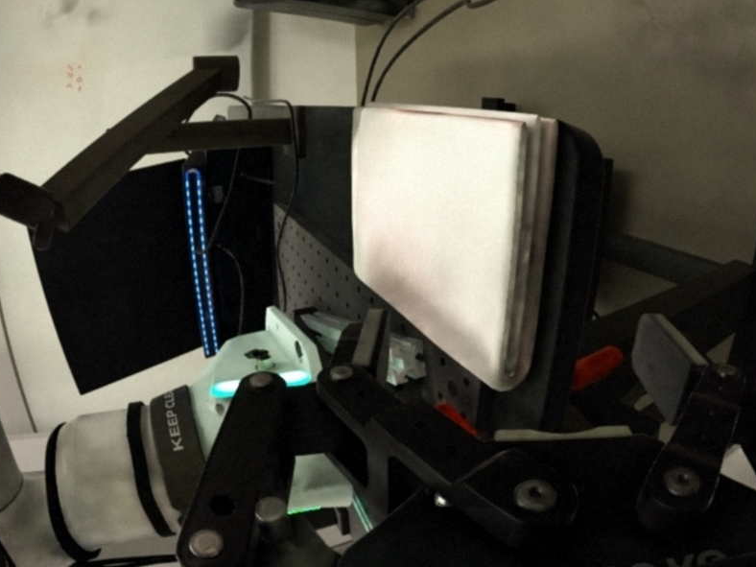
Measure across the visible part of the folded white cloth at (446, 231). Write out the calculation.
Real size ≈ 12.6 cm
Edges: (437, 345), (457, 107)
Apparent size = √((457 - 437)² + (345 - 107)²) = 239 px
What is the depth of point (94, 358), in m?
0.619
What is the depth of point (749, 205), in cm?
74.5
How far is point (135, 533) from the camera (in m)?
0.266
